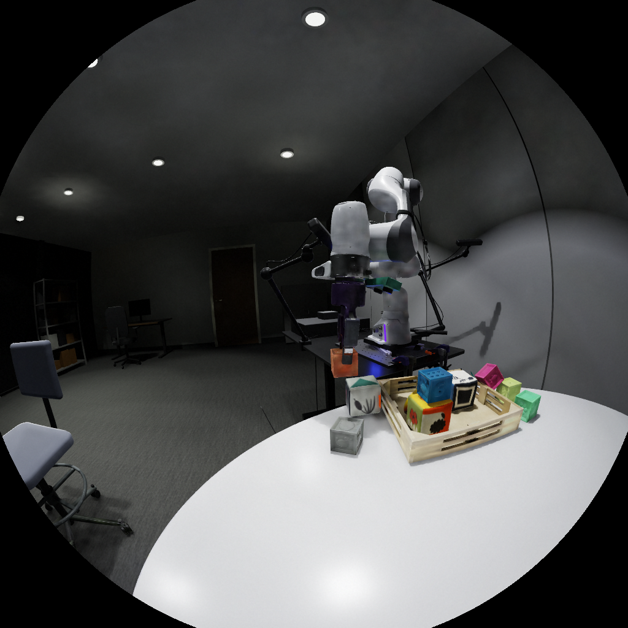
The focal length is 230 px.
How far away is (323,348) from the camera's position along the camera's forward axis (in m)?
1.178

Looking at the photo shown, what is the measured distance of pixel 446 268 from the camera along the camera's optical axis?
1.629 meters

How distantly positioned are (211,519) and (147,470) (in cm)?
142.5

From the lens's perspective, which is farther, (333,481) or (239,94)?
(239,94)

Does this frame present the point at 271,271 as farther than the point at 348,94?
No

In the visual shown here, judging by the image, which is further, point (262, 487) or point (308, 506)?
point (262, 487)

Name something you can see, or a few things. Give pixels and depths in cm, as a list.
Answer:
- grey block (351, 443): 39.0 cm
- blue cube (439, 385): 38.6 cm
- pink cube (493, 381): 46.4 cm
- orange block (346, 369): 48.7 cm

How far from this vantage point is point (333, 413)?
56.0cm

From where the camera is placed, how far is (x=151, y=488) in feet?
2.787

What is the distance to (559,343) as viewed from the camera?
2.346 ft

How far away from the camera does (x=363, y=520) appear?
0.746ft

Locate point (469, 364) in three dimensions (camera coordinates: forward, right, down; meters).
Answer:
(1.433, 1.166, 0.380)

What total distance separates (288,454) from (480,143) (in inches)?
77.33

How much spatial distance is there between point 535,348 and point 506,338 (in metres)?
0.229

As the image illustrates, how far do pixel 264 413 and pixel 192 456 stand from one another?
30.76 inches

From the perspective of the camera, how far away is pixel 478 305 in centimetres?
133.3

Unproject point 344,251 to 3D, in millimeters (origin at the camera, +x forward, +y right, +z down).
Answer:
(457, 62, -127)

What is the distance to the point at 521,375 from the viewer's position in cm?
96.4
